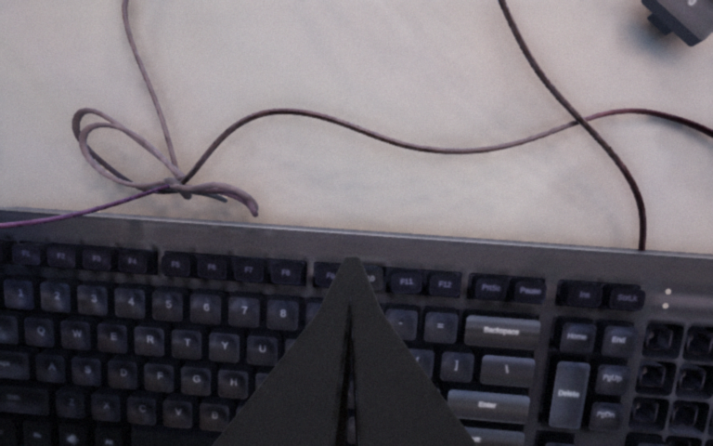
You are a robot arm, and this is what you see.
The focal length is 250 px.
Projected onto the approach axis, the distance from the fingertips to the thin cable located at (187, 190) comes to 3.2 centimeters.
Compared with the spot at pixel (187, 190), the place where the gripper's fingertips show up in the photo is lower.
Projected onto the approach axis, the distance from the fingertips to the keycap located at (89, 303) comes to 0.8 centimeters.
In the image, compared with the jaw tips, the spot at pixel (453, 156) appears higher.
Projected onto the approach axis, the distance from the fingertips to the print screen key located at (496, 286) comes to 0.8 centimeters.
